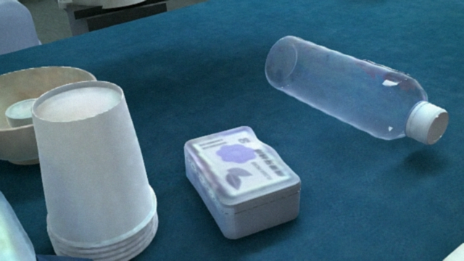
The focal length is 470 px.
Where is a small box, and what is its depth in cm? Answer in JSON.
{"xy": [255, 182], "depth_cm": 31.0}
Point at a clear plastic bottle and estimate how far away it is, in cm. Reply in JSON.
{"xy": [386, 105], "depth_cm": 36.7}
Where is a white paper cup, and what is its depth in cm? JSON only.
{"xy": [60, 213], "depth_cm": 28.1}
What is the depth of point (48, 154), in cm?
26.4
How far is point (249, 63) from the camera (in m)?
0.562
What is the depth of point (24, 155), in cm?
37.1
